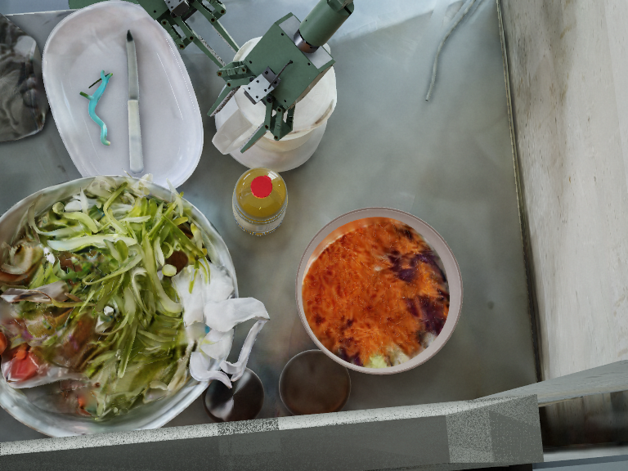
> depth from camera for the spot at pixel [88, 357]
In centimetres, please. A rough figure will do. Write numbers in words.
three hundred one centimetres
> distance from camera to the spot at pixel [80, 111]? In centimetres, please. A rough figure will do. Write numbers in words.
three hundred fifteen centimetres
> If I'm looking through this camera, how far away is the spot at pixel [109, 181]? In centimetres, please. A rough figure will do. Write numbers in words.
three hundred five centimetres
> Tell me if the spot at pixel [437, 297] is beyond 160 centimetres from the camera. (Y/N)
Y
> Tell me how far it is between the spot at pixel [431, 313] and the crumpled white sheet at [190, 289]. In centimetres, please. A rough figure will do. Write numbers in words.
thirty-eight centimetres
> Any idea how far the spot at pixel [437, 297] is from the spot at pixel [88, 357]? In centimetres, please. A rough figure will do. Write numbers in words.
fifty-six centimetres
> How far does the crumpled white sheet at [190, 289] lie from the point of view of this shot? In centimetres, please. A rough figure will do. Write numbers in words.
three hundred two centimetres
